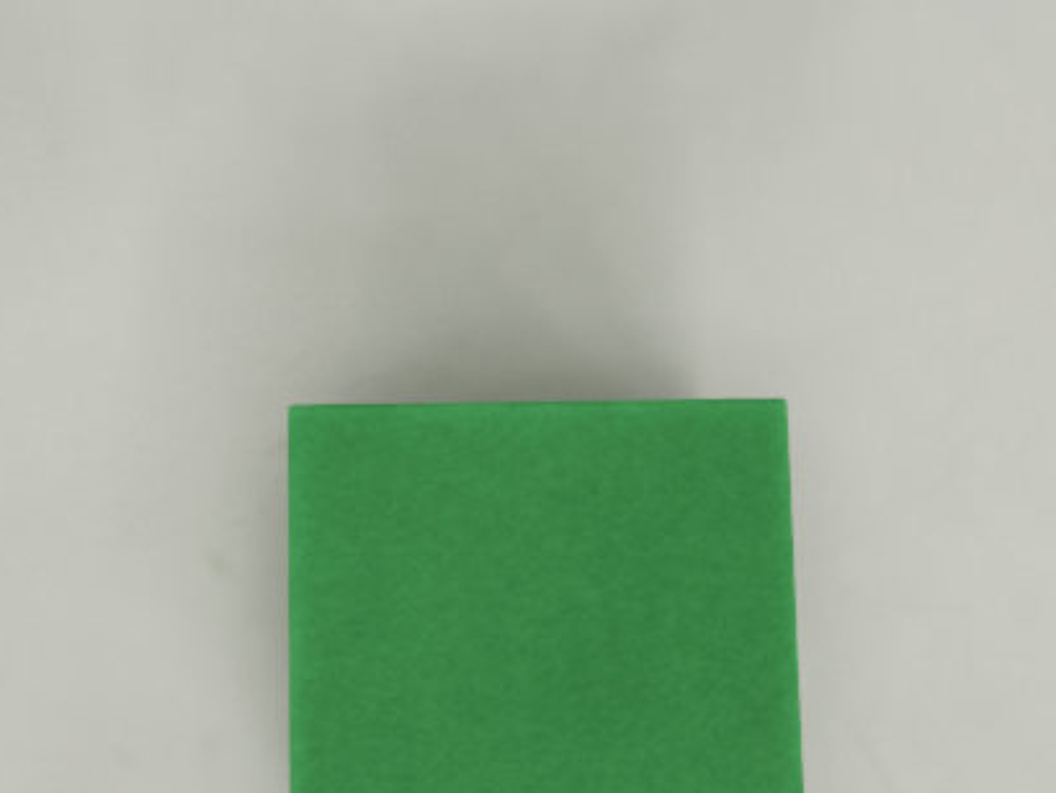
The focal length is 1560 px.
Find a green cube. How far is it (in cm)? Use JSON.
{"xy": [462, 729], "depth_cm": 15.1}
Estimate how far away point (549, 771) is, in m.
0.152
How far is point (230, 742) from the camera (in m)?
0.198
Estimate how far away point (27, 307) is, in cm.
20.3
